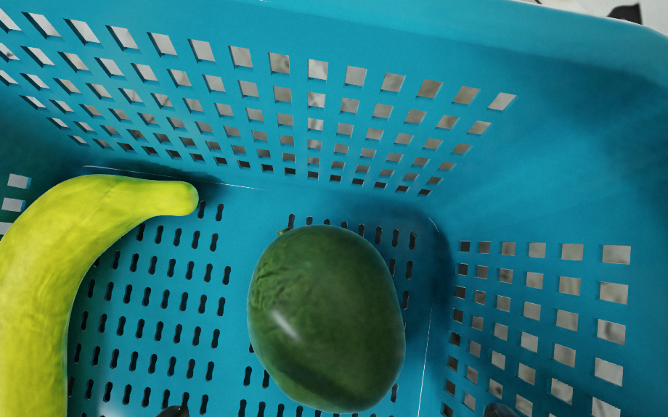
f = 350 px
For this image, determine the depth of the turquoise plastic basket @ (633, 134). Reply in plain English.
Somewhere near 9.2 centimetres.
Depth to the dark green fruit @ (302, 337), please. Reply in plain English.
Maybe 11.4 centimetres.
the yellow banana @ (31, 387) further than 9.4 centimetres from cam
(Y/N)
Y
